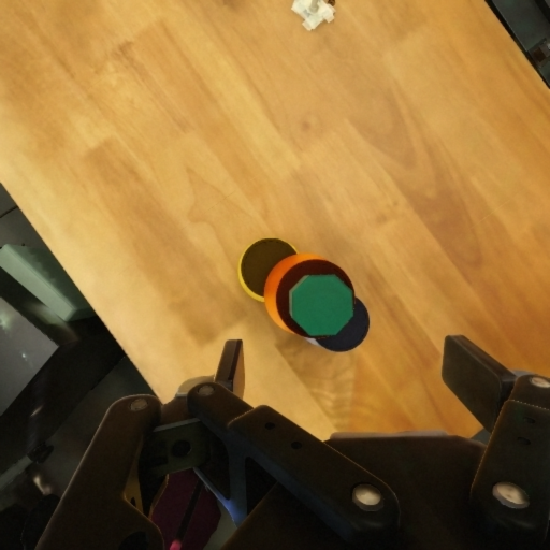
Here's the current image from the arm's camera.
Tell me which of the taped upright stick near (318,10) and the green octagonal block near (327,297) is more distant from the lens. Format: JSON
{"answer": "taped upright stick"}
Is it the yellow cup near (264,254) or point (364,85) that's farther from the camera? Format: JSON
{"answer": "point (364,85)"}
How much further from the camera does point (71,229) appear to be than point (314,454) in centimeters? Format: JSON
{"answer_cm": 35.0}
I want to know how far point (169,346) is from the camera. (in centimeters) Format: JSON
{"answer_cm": 42.4}
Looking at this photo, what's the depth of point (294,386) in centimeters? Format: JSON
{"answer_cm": 42.5}
